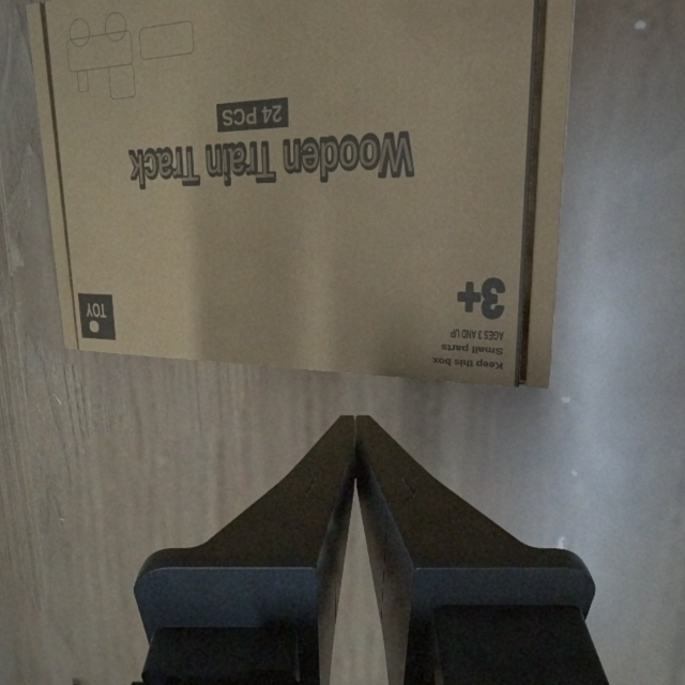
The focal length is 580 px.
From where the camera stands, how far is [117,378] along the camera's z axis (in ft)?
1.12

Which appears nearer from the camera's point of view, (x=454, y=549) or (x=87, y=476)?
(x=454, y=549)

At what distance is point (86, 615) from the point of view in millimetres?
393

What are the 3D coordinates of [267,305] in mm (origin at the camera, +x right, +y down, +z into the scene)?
(-29, -14, 223)

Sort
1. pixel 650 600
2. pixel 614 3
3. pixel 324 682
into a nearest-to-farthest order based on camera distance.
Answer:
pixel 324 682
pixel 614 3
pixel 650 600

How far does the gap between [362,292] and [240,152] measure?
0.07 m

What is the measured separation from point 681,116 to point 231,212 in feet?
0.57

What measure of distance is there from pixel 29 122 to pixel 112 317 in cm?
15.7

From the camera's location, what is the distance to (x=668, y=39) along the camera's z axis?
0.703ft

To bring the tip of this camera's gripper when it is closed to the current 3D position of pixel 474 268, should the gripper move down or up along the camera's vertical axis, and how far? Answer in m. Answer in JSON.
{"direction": "up", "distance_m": 0.048}

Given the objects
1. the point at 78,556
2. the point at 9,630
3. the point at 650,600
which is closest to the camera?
the point at 650,600

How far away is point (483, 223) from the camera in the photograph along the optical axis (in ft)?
0.62

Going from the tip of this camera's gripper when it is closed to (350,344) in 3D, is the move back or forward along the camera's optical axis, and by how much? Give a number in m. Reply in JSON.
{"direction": "forward", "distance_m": 0.051}

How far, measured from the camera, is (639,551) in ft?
0.83

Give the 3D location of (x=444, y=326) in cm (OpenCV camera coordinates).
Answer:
(3.5, -0.5, 20.0)

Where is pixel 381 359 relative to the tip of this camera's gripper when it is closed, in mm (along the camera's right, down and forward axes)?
(10, -17, 48)

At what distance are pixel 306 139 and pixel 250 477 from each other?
7.52 inches

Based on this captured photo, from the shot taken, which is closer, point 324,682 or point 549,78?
point 324,682

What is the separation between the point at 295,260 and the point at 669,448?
173 mm

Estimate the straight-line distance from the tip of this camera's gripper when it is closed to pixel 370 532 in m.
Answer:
0.04

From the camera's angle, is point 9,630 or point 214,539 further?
point 9,630

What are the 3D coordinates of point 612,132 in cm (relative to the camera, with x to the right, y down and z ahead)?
(10.6, -8.2, 22.6)

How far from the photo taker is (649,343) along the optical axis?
23.7 cm

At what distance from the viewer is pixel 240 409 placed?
31.5cm

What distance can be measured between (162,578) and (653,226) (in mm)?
220

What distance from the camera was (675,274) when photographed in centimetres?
22.8

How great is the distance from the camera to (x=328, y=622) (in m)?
0.11
